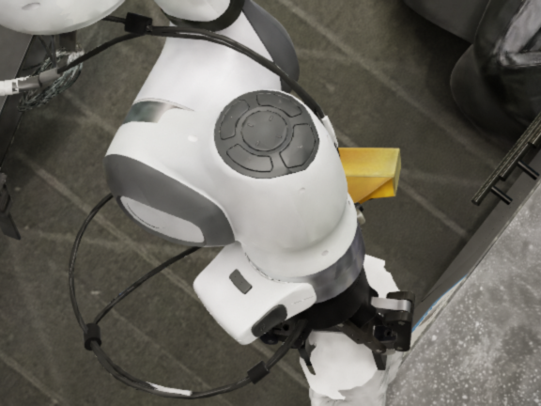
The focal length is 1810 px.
<question>What depth does the camera see pixel <331, 250> at, in m?</question>
<answer>1.31 m</answer>
<question>Guess how far pixel <304, 110> is from the lens. Measure in m.</question>
<answer>1.24 m</answer>
<question>For this image, determine the depth of pixel <15, 63>. Measure in m.</question>
<answer>1.76 m</answer>
<question>Taking 0.46 m as the threshold, is pixel <74, 27> beyond it from the camera? Return a boolean.</question>
<answer>true</answer>
<question>Depth reading at pixel <253, 221>, in m?</question>
<answer>1.26 m</answer>
<question>How far does pixel <237, 292> lie from the point of view of this shot, in m?</question>
<answer>1.34 m</answer>
